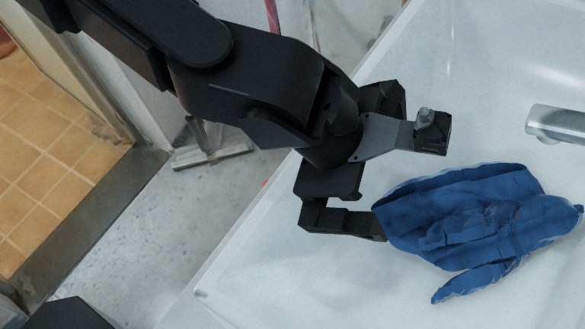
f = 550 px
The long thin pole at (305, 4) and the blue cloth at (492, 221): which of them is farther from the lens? long thin pole
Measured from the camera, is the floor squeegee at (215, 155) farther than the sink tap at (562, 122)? yes
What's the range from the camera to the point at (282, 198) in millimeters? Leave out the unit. 588
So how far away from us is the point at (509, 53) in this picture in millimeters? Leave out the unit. 704
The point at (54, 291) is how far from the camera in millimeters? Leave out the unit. 1635
